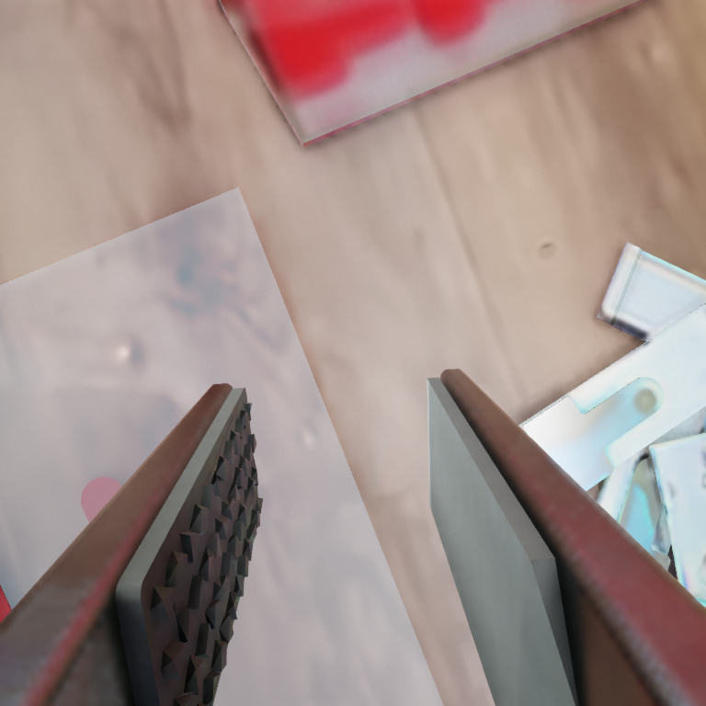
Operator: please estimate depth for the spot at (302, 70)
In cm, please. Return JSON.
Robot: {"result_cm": 13.3}
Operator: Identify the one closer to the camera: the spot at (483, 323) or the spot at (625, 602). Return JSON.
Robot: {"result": "spot at (625, 602)"}
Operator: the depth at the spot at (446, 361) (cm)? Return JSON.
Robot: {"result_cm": 13.4}
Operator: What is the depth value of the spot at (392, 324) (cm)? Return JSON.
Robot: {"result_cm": 13.3}
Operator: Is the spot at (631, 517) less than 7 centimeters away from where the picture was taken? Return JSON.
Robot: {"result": false}
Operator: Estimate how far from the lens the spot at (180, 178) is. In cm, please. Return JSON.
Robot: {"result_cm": 13.1}
